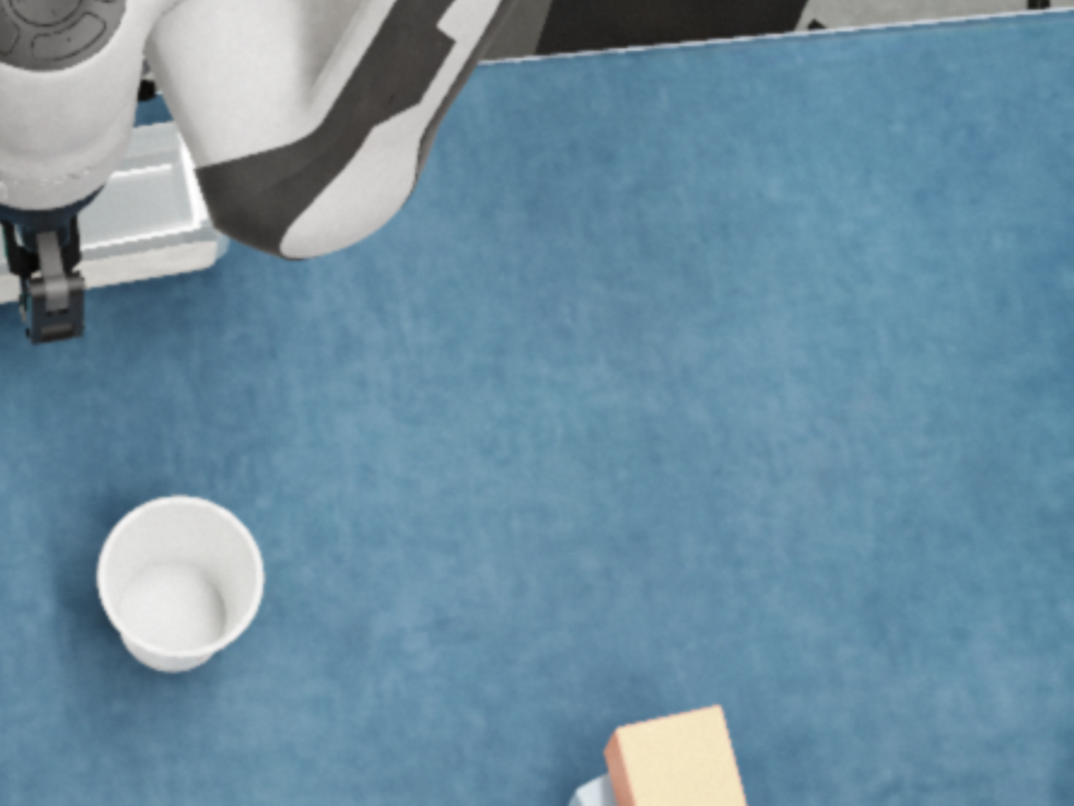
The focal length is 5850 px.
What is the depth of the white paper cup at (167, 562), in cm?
269.2
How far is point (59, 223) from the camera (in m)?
2.643
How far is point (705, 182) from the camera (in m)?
2.821
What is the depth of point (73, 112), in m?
2.469
